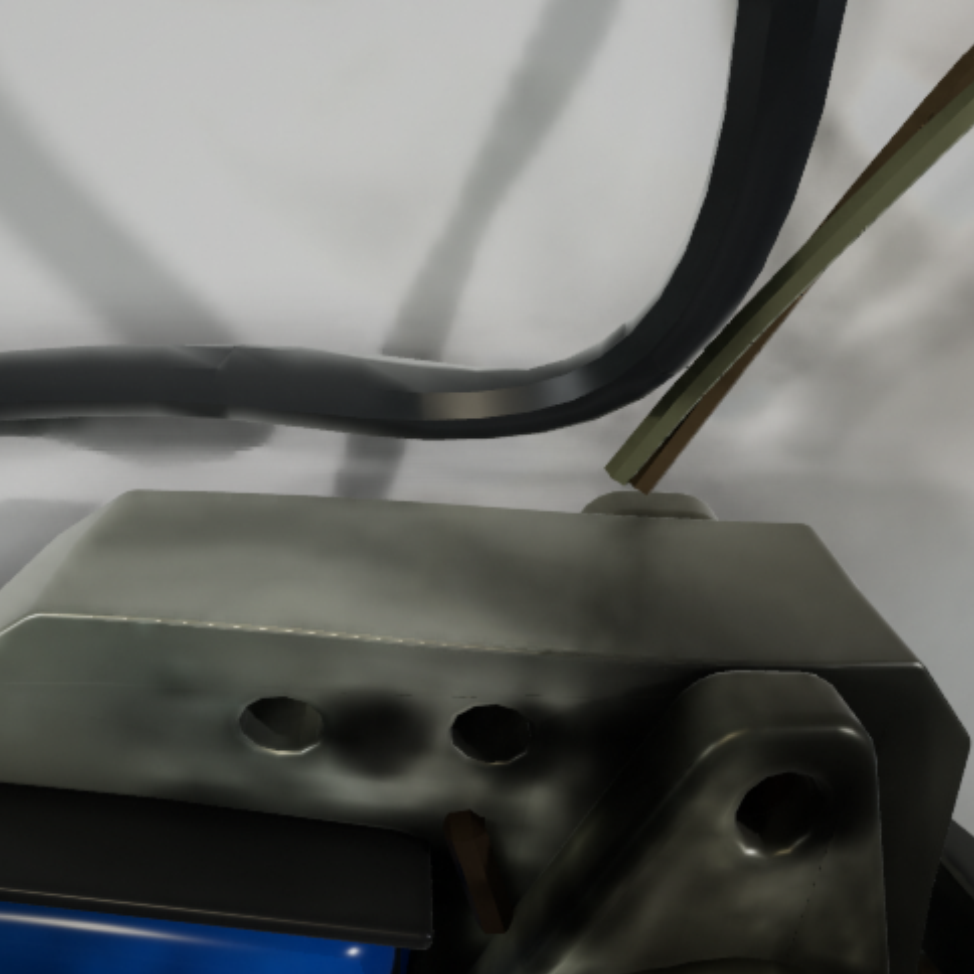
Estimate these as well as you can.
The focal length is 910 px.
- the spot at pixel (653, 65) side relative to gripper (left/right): right
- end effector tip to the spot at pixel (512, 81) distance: 3 inches
